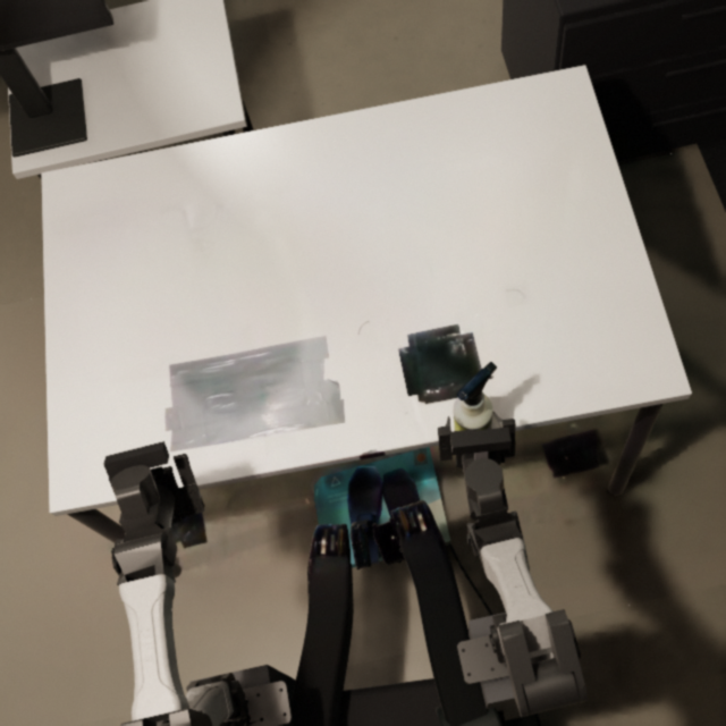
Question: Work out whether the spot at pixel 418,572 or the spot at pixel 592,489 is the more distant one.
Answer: the spot at pixel 592,489

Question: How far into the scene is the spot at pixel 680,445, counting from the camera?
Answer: roughly 2.52 metres

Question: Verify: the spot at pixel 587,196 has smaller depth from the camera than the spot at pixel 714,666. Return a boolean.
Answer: true

